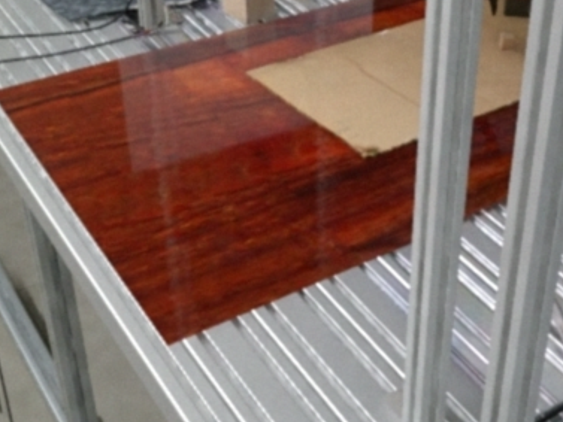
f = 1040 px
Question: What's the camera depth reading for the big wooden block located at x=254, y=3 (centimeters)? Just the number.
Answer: 168

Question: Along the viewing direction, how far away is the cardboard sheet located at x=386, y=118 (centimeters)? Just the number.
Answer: 141

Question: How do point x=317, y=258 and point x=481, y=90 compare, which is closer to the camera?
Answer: point x=317, y=258

